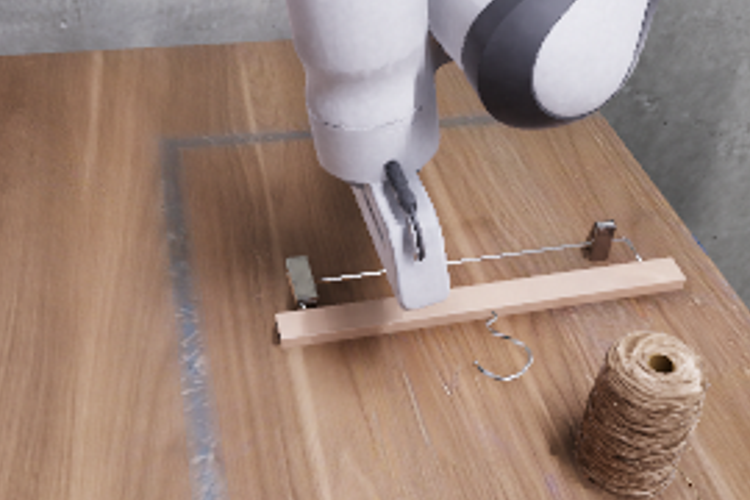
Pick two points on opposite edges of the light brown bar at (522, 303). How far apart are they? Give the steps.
Actual size: about 35.3 cm
Endpoints: (277, 333), (682, 285)
Size in pixels = sqrt((682 - 277)^2 + (333 - 285)^2) = 408 px
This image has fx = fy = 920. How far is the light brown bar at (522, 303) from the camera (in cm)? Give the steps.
Distance from the camera = focal length * actual size / size in pixels = 920 * 35.3 / 408 = 79.6 cm
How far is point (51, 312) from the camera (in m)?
0.773
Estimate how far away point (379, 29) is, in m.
0.545
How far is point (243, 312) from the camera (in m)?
0.778
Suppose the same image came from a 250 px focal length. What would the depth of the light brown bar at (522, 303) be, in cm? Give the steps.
Distance from the camera = focal length * actual size / size in pixels = 250 * 35.3 / 408 = 21.6 cm
